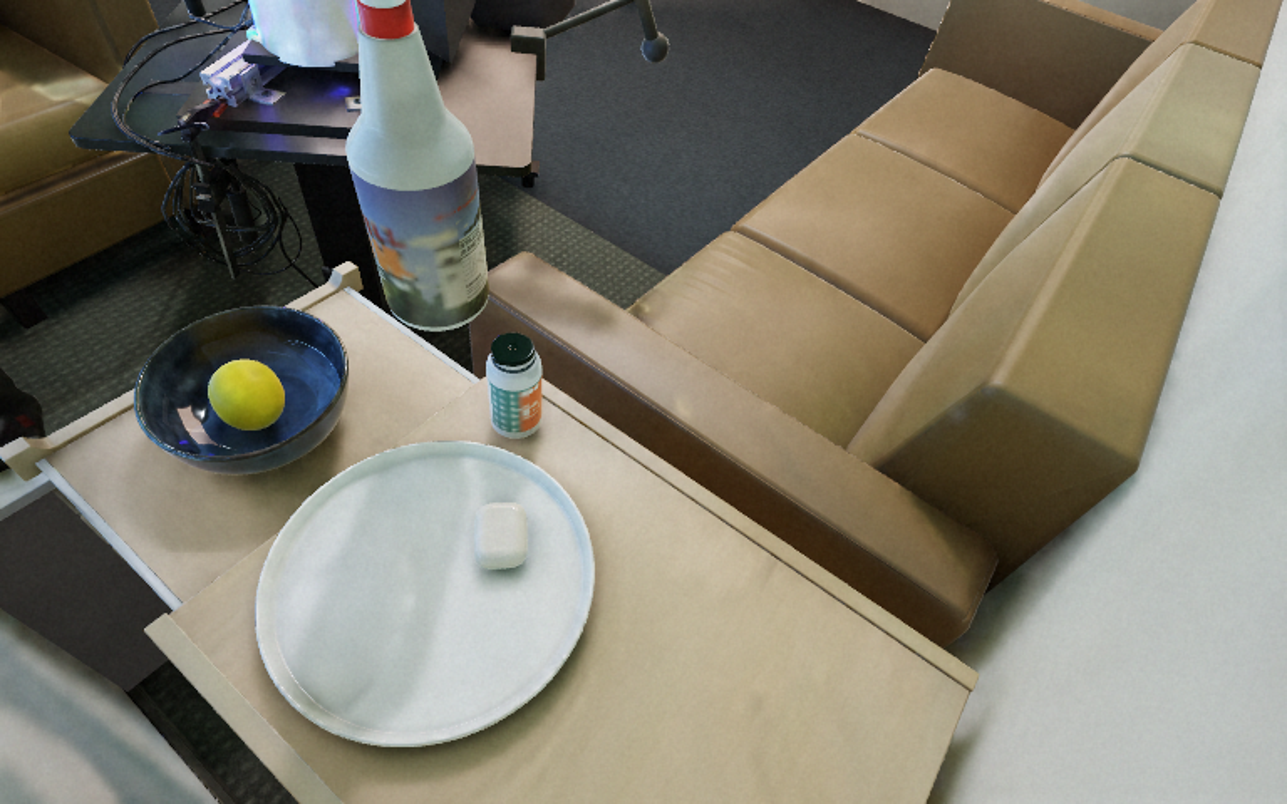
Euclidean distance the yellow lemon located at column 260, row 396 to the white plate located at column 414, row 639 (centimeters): 29
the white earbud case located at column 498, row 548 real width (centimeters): 4
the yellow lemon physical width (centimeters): 7
